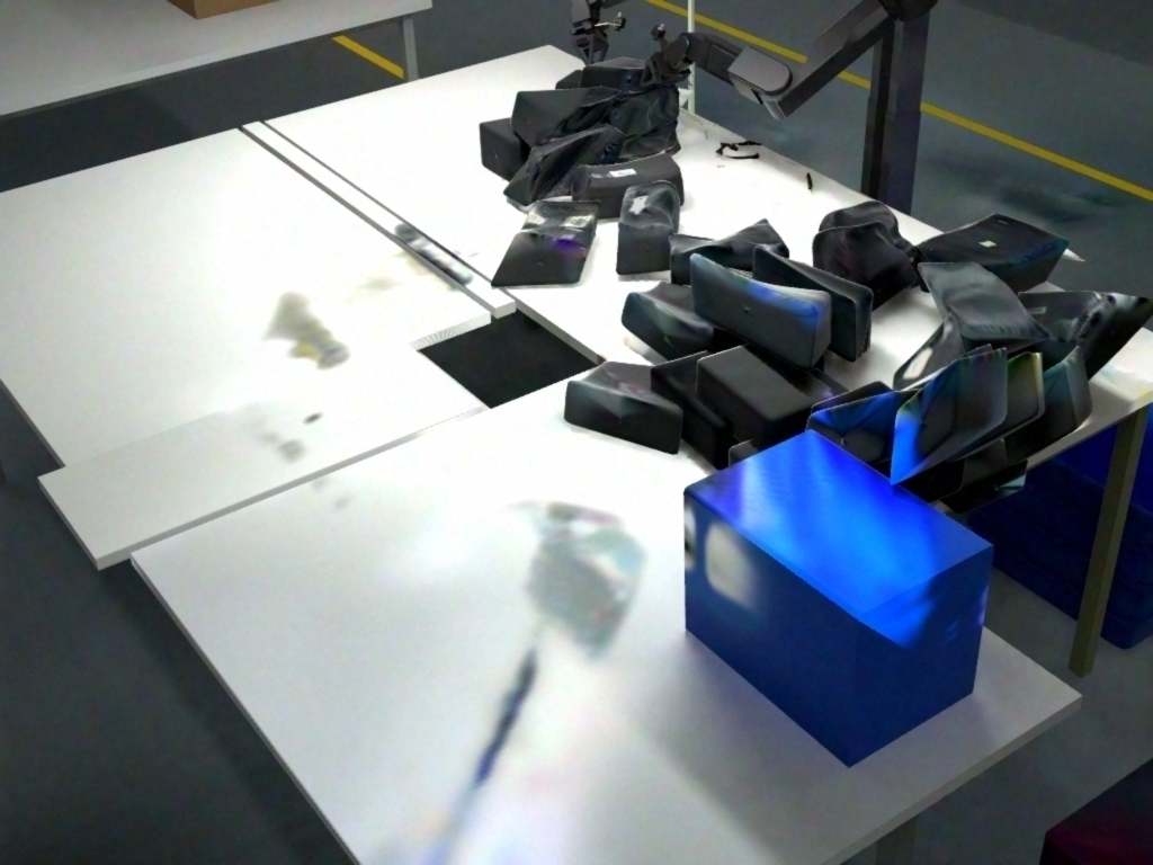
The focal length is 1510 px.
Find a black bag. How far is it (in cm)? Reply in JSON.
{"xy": [533, 178], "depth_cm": 363.9}
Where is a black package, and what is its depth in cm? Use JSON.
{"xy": [539, 255], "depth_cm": 337.4}
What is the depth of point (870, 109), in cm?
390.6
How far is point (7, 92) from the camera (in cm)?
448.4
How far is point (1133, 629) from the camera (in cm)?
345.0
